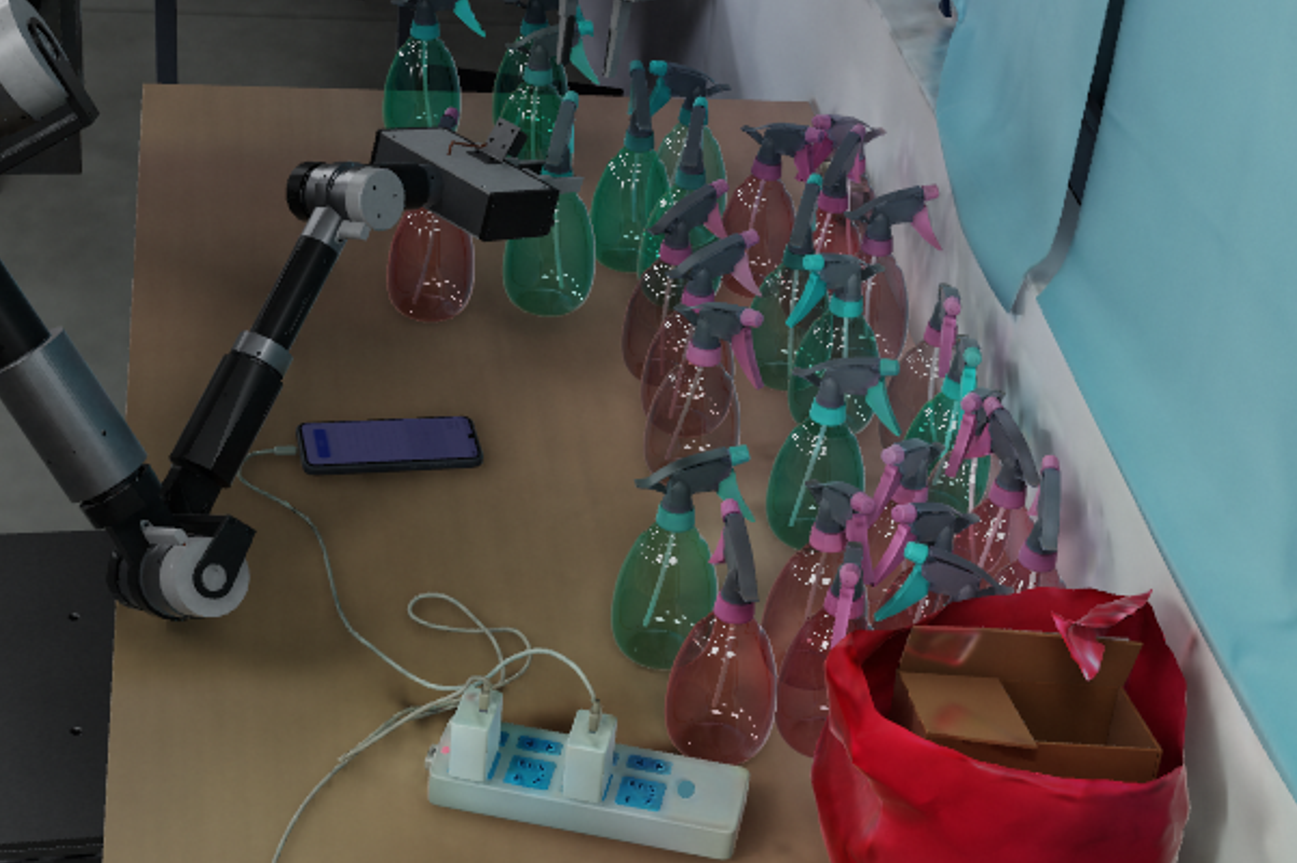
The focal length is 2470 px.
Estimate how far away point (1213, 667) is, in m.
1.762
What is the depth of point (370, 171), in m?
1.999
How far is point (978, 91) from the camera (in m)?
2.438
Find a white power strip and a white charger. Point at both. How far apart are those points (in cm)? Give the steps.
White power strip: at (639, 797), depth ~ 184.7 cm
White charger: at (592, 732), depth ~ 182.0 cm
Difference across the image ~ 6.1 cm
Depth difference = 184.7 - 182.0 = 2.7 cm
Total distance = sqrt(difference across the image**2 + depth difference**2) = sqrt(6.1**2 + 2.7**2) = 6.7 cm
